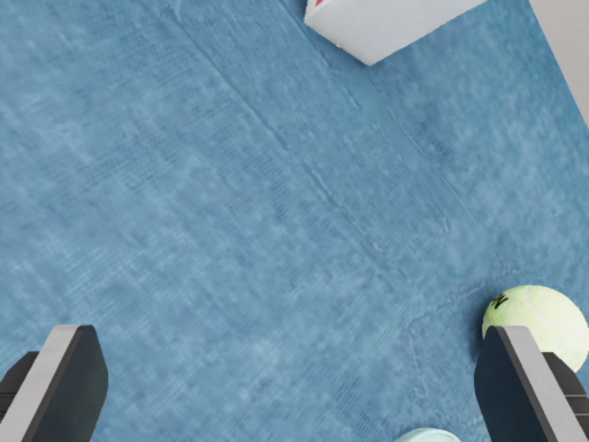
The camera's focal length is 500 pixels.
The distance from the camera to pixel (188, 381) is 23.5 cm.
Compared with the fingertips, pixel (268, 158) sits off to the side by 1.4 cm to the left.
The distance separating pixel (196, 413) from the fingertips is 14.0 cm.
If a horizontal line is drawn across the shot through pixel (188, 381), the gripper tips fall above it.
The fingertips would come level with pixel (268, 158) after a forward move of 16.7 cm.
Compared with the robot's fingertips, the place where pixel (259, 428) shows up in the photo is lower.
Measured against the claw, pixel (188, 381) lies left.
